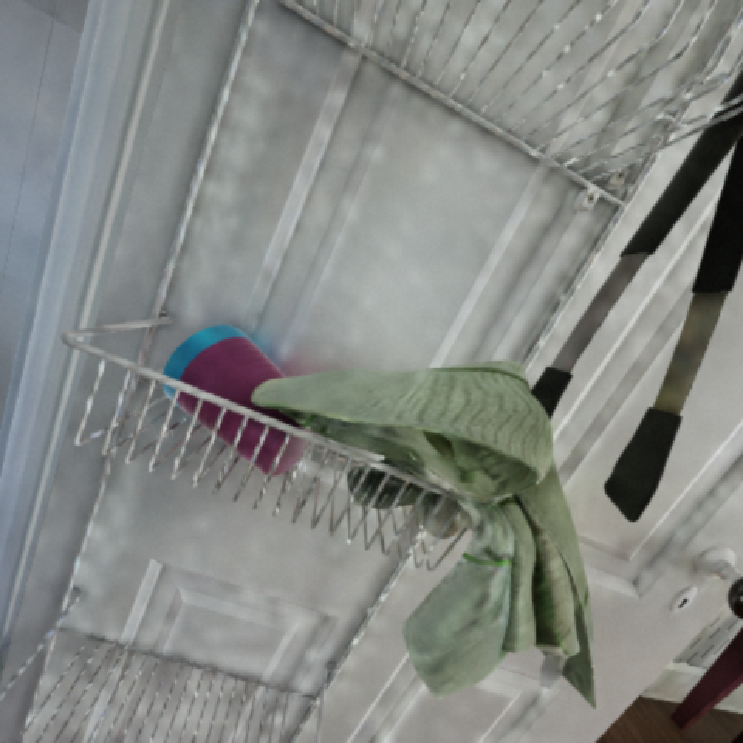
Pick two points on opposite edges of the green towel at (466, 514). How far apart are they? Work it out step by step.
Actual span ~ 25.8 cm
Edge pixels: (379, 370), (570, 684)
Apparent span = sqrt((570 - 379)**2 + (684 - 370)**2) = 368 px
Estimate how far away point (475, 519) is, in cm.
18.5
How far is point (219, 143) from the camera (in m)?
0.254
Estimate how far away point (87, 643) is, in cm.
38.2
